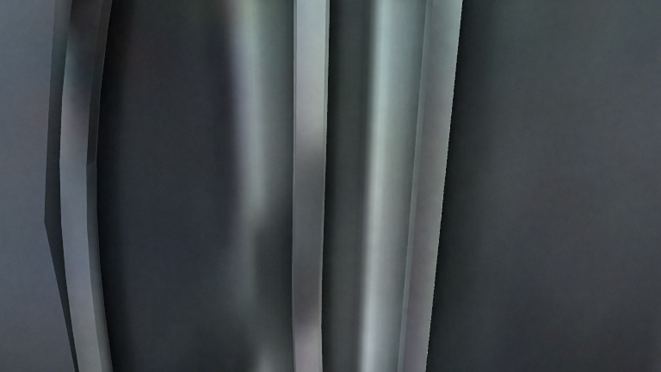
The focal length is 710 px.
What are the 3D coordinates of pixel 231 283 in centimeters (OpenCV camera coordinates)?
(-0.9, 0.8, 6.2)

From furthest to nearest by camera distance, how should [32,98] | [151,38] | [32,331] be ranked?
1. [32,331]
2. [32,98]
3. [151,38]

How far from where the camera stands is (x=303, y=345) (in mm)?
59

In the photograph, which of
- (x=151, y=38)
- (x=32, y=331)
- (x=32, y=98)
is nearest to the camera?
(x=151, y=38)

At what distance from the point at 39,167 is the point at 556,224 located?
0.349ft

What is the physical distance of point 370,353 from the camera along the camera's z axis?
64 millimetres

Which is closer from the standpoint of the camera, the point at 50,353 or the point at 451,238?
the point at 451,238

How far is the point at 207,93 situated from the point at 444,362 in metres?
0.032

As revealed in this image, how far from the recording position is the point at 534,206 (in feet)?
0.188

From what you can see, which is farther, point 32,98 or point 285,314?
point 32,98

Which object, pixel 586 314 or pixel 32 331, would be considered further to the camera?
pixel 32 331

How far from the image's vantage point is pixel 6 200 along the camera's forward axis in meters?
0.137

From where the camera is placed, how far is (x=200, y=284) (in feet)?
0.203

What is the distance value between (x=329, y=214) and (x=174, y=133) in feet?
0.046

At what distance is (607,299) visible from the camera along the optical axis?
0.198 feet

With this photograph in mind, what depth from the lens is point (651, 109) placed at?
0.176 feet

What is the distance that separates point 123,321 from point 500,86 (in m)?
0.038

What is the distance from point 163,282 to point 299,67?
2.4 centimetres

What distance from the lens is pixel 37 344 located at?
0.152m

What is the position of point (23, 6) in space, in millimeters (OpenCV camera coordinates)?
(-52, -31, 122)

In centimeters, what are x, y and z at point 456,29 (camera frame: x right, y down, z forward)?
(0.8, -1.0, 4.8)

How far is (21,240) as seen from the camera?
0.463 feet
